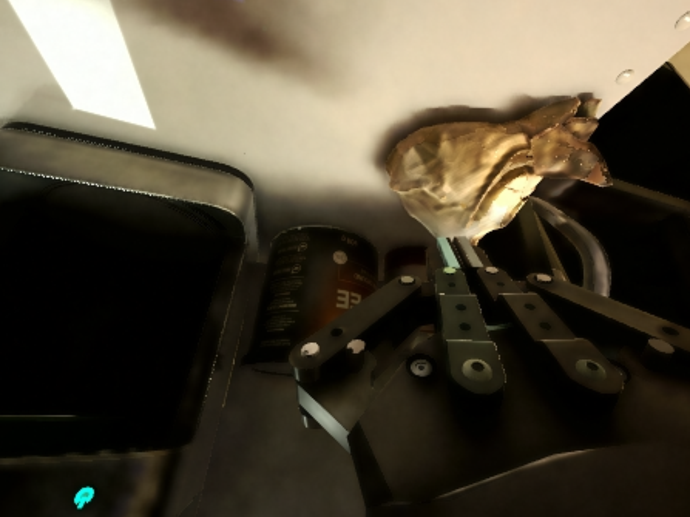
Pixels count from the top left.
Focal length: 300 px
**What depth would a depth sensor at the camera report for the crumpled bag at (466, 178)?**
214 mm

**What depth would a depth sensor at the camera report for the point at (366, 380)?**
88 mm

**What depth would a depth sensor at the camera report for the point at (439, 108)?**
214 mm

**What depth would a depth sensor at the camera report for the point at (318, 230)?**
376 mm

**What depth would a depth sensor at the camera report for the point at (650, 53)?**
158 mm

